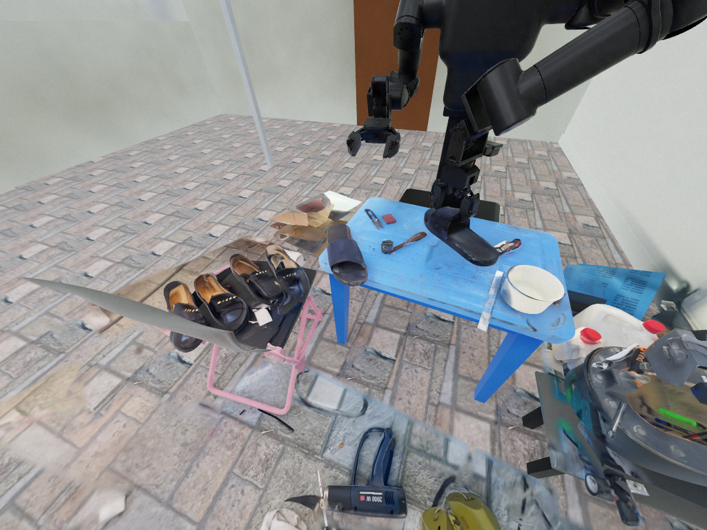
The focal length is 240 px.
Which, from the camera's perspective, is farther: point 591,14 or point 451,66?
point 451,66

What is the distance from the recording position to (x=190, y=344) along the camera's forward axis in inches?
28.36

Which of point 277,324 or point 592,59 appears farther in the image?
point 277,324

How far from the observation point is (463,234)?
714mm

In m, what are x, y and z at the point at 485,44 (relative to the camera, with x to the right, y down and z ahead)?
(0.368, -0.614, 0.667)

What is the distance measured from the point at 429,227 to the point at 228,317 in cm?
71.1

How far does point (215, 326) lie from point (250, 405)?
355 mm

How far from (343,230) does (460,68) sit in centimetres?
61.4

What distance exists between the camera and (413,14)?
0.683 meters

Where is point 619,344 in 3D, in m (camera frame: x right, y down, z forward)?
(0.961, 0.286, 0.866)

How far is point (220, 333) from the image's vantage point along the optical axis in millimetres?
478

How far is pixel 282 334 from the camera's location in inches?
30.83

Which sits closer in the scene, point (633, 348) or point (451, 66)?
point (633, 348)

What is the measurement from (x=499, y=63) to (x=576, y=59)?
11.6 cm

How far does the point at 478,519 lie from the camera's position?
2.219 feet

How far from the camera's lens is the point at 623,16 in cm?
37.5

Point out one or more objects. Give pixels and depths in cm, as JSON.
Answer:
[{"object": "folding chair", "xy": [272, 331], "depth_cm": 79.0}, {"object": "black slide sandal", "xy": [437, 221], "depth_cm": 71.5}, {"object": "black loafer", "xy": [299, 282], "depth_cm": 83.6}]

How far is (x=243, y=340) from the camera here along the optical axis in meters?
0.770
